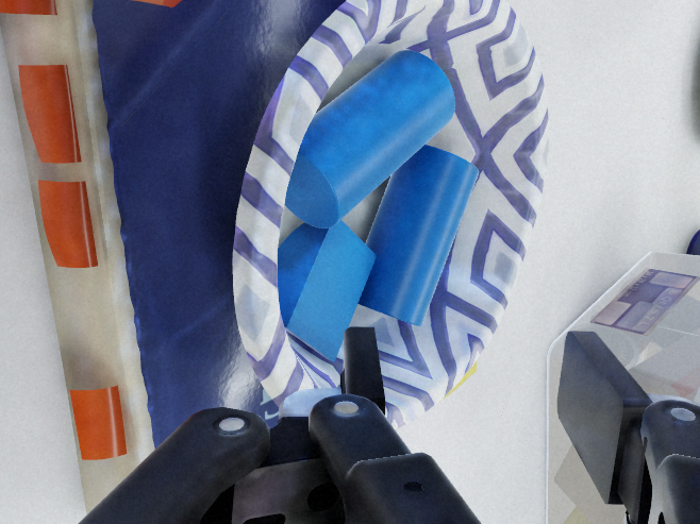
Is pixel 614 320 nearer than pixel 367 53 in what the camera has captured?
No

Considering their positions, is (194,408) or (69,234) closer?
(69,234)

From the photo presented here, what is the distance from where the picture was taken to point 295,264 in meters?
0.24

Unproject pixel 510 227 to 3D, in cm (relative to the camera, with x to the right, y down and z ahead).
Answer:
(6.3, -1.3, 29.2)

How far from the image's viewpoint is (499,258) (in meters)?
0.29

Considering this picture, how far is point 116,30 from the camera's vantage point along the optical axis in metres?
0.19

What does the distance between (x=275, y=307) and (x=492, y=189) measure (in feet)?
0.41

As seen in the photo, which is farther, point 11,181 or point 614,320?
point 614,320

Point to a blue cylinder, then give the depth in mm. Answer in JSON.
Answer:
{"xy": [375, 135], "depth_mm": 222}

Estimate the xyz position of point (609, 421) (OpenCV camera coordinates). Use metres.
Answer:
(0.049, 0.030, 0.141)

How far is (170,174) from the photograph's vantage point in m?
0.21

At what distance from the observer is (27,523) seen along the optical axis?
0.850 ft

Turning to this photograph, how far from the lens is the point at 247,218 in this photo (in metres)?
0.19

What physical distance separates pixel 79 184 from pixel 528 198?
6.48 inches

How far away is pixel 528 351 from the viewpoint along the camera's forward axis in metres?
0.50

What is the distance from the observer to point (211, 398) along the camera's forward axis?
244 mm

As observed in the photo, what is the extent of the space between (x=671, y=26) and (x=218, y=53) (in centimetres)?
42.7

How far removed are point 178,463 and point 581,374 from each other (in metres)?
0.09
